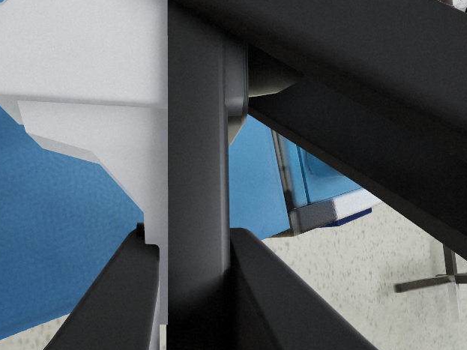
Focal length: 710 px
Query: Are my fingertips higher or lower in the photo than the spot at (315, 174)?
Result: Lower.
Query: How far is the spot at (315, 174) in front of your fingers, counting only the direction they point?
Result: Roughly 30 centimetres.
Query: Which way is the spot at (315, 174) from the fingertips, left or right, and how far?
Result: 9 centimetres to the right.
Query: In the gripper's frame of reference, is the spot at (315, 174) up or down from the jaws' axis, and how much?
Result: 18 centimetres down.
